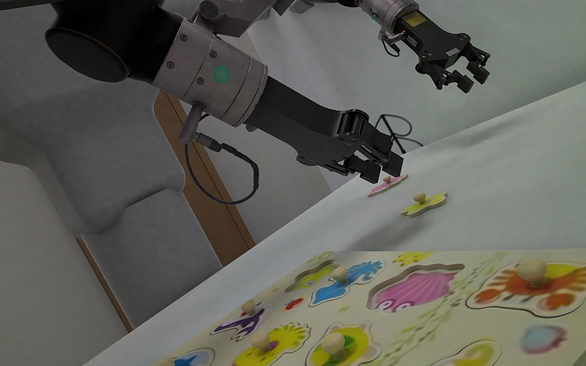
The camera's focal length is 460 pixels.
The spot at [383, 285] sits 305 millimeters from the camera.
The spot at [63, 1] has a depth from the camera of 286 millimeters.
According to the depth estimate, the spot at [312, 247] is 542 millimeters from the camera.
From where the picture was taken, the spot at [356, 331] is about 253 millimeters away.
